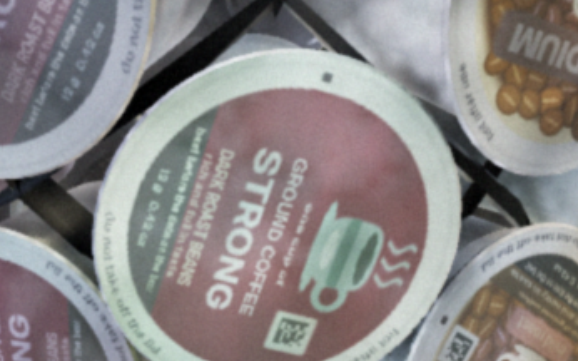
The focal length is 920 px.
Camera distance of point x=121, y=229 (millimetres)? About 122 millimeters.
Estimate, in the real 3D scene, the distance from point x=121, y=229 to point x=17, y=204. [millimetres] About 119 millimeters.
Tell me which of point x=17, y=204 and point x=371, y=97 is more distant from the lens. Point x=17, y=204.
What is the depth value of point x=179, y=171 (millimetres)? About 120 millimeters.
Say how far point x=371, y=97 is from point x=179, y=171. [millimetres] About 26 millimeters.
